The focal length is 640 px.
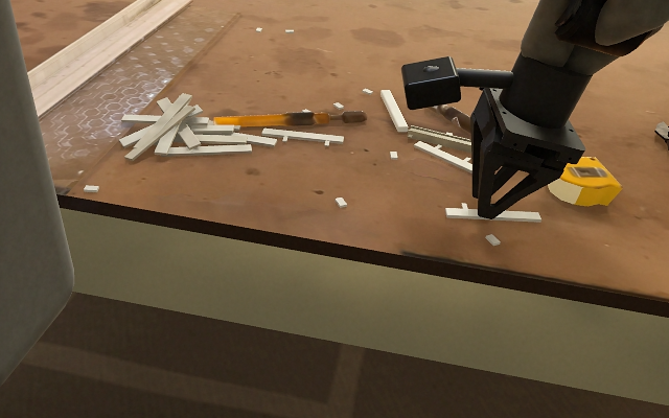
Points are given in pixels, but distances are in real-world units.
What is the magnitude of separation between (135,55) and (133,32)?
0.064m

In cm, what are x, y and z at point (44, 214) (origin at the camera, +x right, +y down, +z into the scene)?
(-11.1, 0.2, 24.4)

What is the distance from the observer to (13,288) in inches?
9.18

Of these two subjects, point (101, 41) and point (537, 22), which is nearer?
point (537, 22)

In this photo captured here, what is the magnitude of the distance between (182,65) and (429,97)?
16.26 inches

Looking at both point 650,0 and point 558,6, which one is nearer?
point 650,0

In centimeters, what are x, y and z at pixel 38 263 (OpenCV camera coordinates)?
(-11.4, 2.1, 24.6)

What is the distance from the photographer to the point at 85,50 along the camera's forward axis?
2.594 ft

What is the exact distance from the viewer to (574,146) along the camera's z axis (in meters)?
0.480

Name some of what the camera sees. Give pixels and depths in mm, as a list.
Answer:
- cream moulding strip (117, 31): 852 mm
- white plastic strip (529, 215): 577 mm
- translucent patterned sheet (106, 102): 700 mm

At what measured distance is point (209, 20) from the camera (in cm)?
92.5

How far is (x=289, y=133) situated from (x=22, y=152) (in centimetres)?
45.6

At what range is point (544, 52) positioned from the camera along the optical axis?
0.464 m

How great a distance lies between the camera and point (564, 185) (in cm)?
59.2

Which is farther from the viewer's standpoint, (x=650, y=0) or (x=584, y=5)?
(x=584, y=5)

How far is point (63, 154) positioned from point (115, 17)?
324 millimetres

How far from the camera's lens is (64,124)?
656 mm

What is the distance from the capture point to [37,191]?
0.778 ft
